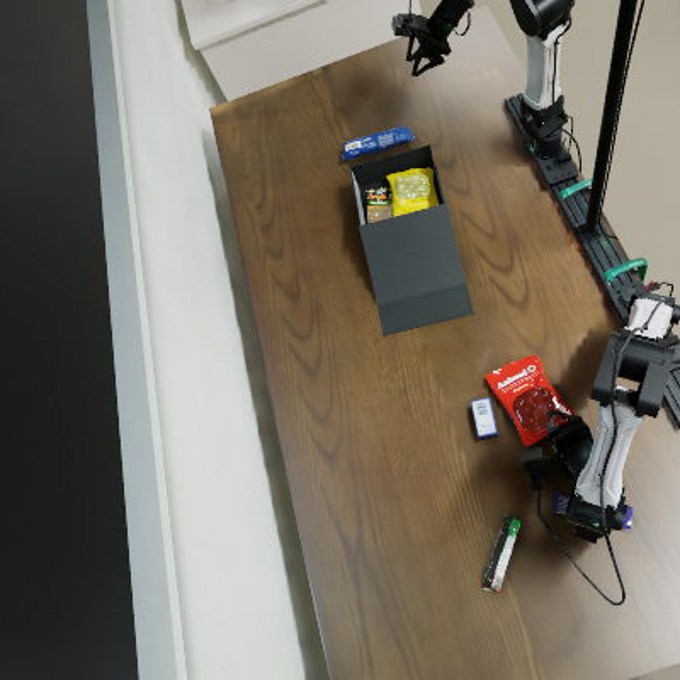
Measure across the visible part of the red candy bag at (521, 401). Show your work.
Physical size ≈ 9.7 cm
Edges: (506, 411), (550, 385)
Apparent size = √((550 - 506)² + (411 - 385)²) = 51 px
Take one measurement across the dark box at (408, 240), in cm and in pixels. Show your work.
Physical size ≈ 20.3 cm
Edges: (364, 251), (453, 229)
Apparent size = √((453 - 364)² + (251 - 229)²) = 92 px
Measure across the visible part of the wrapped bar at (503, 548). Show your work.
Physical size ≈ 13.2 cm
Edges: (490, 589), (514, 517)
Apparent size = √((514 - 490)² + (589 - 517)²) = 76 px
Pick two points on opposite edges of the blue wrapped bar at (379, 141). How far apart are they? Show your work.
Physical size ≈ 17.3 cm
Edges: (343, 152), (411, 133)
Apparent size = √((411 - 343)² + (152 - 133)²) = 71 px
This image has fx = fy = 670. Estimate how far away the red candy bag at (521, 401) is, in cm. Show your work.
Depth = focal length × physical size / apparent size = 670 × 9.7 / 51 = 127.4 cm
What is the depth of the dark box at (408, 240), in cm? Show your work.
Depth = focal length × physical size / apparent size = 670 × 20.3 / 92 = 147.8 cm
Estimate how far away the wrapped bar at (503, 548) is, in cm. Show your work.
Depth = focal length × physical size / apparent size = 670 × 13.2 / 76 = 116.4 cm
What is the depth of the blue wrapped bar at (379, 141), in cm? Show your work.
Depth = focal length × physical size / apparent size = 670 × 17.3 / 71 = 163.3 cm
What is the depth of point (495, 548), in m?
1.182
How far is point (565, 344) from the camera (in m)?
1.344
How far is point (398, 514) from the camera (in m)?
1.259
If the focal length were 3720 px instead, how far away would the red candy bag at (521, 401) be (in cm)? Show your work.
Depth = focal length × physical size / apparent size = 3720 × 9.7 / 51 = 707.5 cm
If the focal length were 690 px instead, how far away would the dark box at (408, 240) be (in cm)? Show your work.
Depth = focal length × physical size / apparent size = 690 × 20.3 / 92 = 152.2 cm
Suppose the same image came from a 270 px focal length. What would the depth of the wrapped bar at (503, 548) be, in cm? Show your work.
Depth = focal length × physical size / apparent size = 270 × 13.2 / 76 = 46.9 cm
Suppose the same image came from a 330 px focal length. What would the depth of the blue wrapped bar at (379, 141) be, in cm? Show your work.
Depth = focal length × physical size / apparent size = 330 × 17.3 / 71 = 80.4 cm
